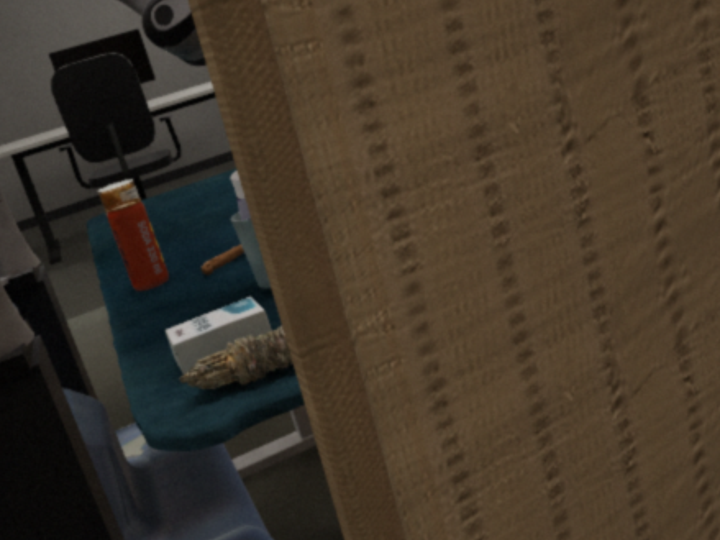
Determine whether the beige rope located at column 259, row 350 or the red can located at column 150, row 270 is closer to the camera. beige rope
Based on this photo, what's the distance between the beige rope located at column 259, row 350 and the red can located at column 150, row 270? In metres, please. 0.51
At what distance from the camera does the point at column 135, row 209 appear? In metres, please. 1.29
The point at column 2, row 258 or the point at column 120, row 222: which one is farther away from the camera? point at column 2, row 258
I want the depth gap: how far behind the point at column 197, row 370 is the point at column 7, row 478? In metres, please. 0.28
